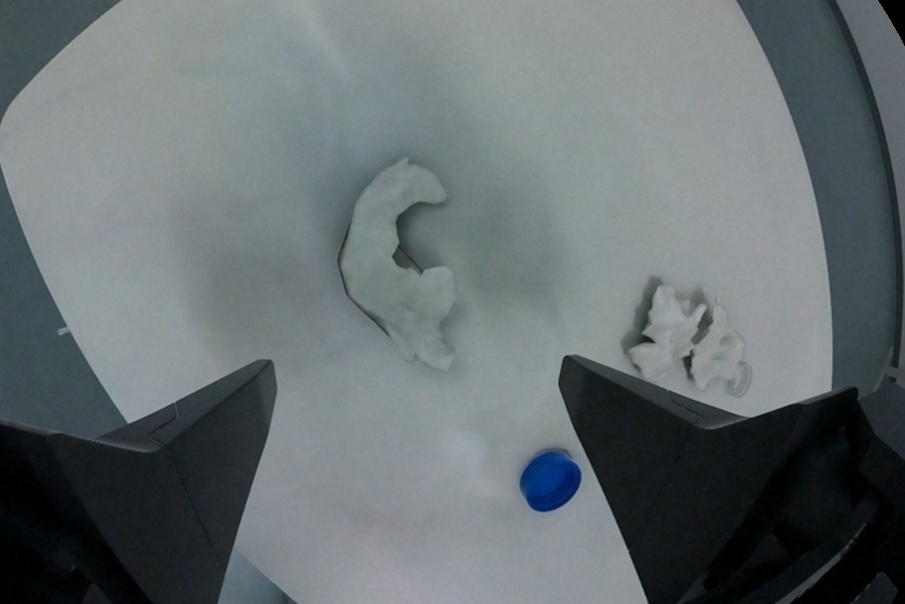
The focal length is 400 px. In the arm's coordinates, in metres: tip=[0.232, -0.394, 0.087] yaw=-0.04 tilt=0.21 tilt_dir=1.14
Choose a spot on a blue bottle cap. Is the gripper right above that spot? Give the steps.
Blue bottle cap: at (543, 475)
Spot straight below the gripper: (399, 336)
Error right in the picture ≈ 0.098 m
Error up in the picture ≈ -0.104 m
Picture right, in the arm's axes = (cos(yaw), sin(yaw)) = (cos(-0.04), sin(-0.04)) = (0.999, -0.040)
Picture up, in the arm's axes = (-sin(yaw), cos(yaw)) = (0.040, 0.999)
Move = error right · picture right + error up · picture up = 0.098 · (0.999, -0.040) + (-0.104) · (0.040, 0.999) = (0.094, -0.108) m
Goal = tip + move = (0.232, -0.394) + (0.094, -0.108) = (0.326, -0.502) m
Length of the move = √(0.094² + (-0.108)²) = 0.143 m
Lined up (within 0.02 m)? 0.143 ≥ 0.02, so no
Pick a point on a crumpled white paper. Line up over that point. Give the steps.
Crumpled white paper: at (716, 342)
Spot straight below the gripper: (399, 336)
Error right in the picture ≈ 0.216 m
Error up in the picture ≈ -0.018 m
Picture right, in the arm's axes = (cos(yaw), sin(yaw)) = (cos(-0.04), sin(-0.04)) = (0.999, -0.040)
Picture up, in the arm's axes = (-sin(yaw), cos(yaw)) = (0.040, 0.999)
Move = error right · picture right + error up · picture up = 0.216 · (0.999, -0.040) + (-0.018) · (0.040, 0.999) = (0.215, -0.027) m
Goal = tip + move = (0.232, -0.394) + (0.215, -0.027) = (0.447, -0.421) m
Length of the move = √(0.215² + (-0.027)²) = 0.217 m
Already lined up (within 0.02 m)? 0.217 ≥ 0.02, so no
